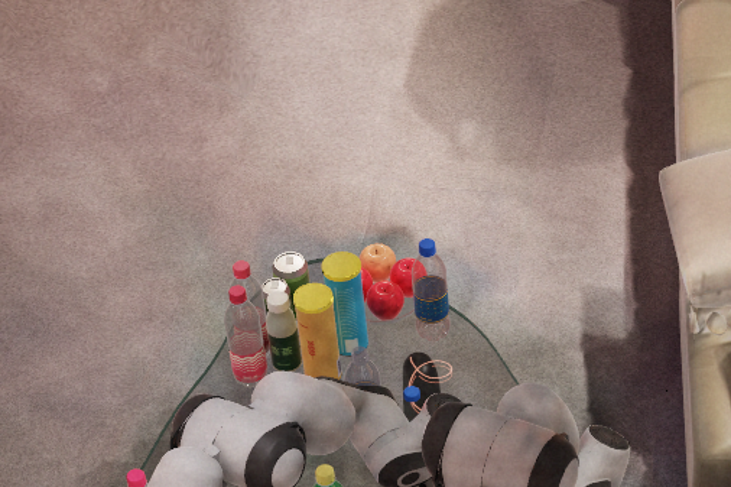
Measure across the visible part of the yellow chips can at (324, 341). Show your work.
Physical span: about 6.7 cm
Edges: (300, 345), (337, 340)
Span in pixels = sqrt((337 - 300)^2 + (345 - 340)^2) = 37 px
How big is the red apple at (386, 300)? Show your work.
Physical span: about 7.2 cm
Edges: (372, 286), (399, 313)
Span in pixels = sqrt((399 - 372)^2 + (313 - 286)^2) = 38 px
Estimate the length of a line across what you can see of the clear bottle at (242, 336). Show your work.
Physical span: about 6.2 cm
Edges: (226, 339), (261, 333)
Span in pixels = sqrt((261 - 226)^2 + (339 - 333)^2) = 36 px
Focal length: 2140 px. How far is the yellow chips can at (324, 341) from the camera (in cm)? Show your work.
Distance = focal length * physical span / span in pixels = 2140 * 6.7 / 37 = 387.5 cm
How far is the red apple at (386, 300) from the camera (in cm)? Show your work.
Distance = focal length * physical span / span in pixels = 2140 * 7.2 / 38 = 405.5 cm
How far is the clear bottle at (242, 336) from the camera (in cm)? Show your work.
Distance = focal length * physical span / span in pixels = 2140 * 6.2 / 36 = 368.6 cm
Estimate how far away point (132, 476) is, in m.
3.49
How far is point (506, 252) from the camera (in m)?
4.71
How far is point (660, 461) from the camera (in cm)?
426.2
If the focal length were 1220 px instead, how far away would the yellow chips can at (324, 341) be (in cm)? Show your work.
Distance = focal length * physical span / span in pixels = 1220 * 6.7 / 37 = 220.9 cm
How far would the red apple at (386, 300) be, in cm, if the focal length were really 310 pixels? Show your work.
Distance = focal length * physical span / span in pixels = 310 * 7.2 / 38 = 58.7 cm
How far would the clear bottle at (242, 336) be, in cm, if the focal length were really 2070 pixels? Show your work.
Distance = focal length * physical span / span in pixels = 2070 * 6.2 / 36 = 356.5 cm
